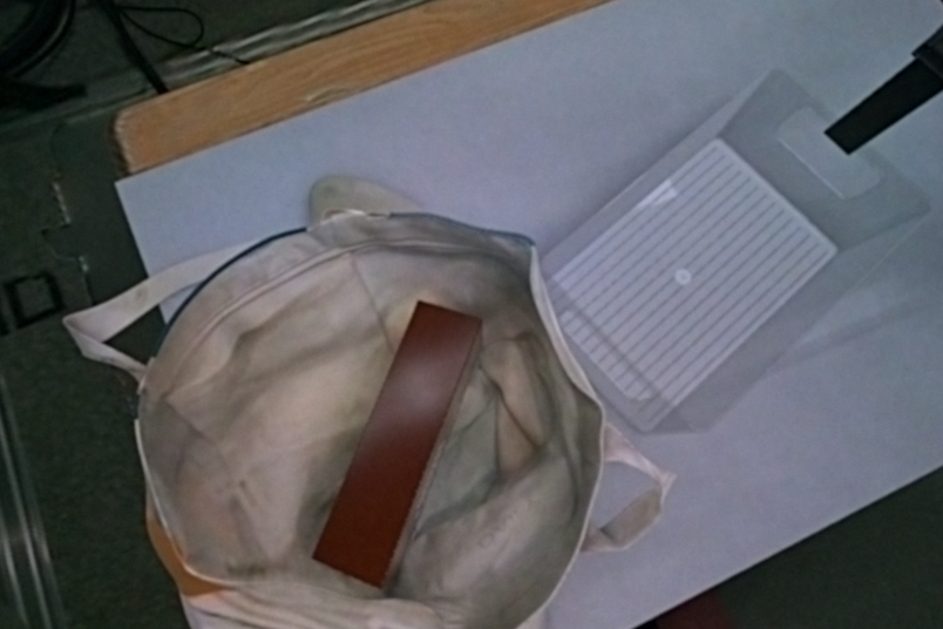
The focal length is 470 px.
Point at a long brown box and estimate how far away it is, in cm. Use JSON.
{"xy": [375, 480], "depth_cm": 29.6}
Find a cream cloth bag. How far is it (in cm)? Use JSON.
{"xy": [222, 458], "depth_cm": 33.2}
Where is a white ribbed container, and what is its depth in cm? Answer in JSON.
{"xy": [738, 205], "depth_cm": 41.4}
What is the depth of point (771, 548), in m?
0.366
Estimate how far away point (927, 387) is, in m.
0.393
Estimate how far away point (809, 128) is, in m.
0.437
